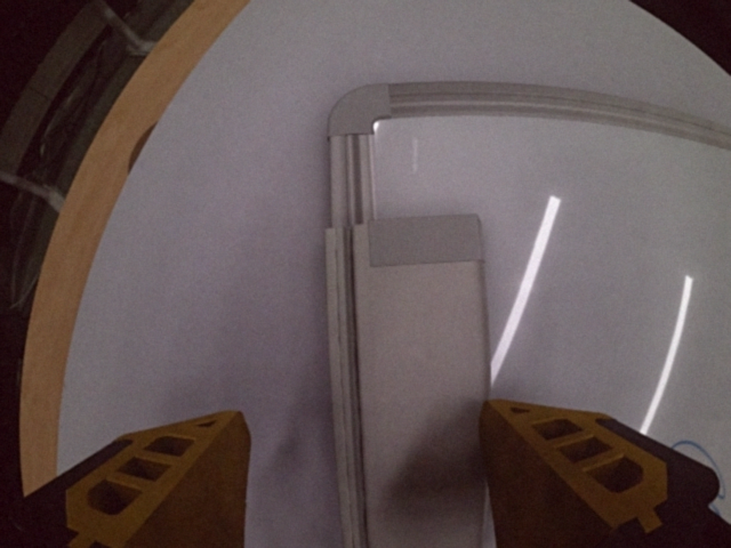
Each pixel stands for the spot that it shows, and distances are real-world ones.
Q1. Any idea how far the spot at pixel (314, 403) is from the spot at pixel (56, 367)?
A1. 21.0 centimetres

Q2. distance camera the spot at pixel (504, 208)
A2. 10.7 centimetres

Q3. In this picture, how far from the camera is the spot at pixel (410, 13)?
A3. 13.8 centimetres

Q4. what's the real distance the spot at pixel (471, 57) to the spot at pixel (47, 170)
A4. 176.9 centimetres

Q5. How much distance separates the camera from the spot at pixel (56, 367)?
A5. 15.7 centimetres

Q6. is the spot at pixel (314, 403) nearer to camera compared to the spot at pixel (601, 457)
Reply YES or NO.
A6. NO

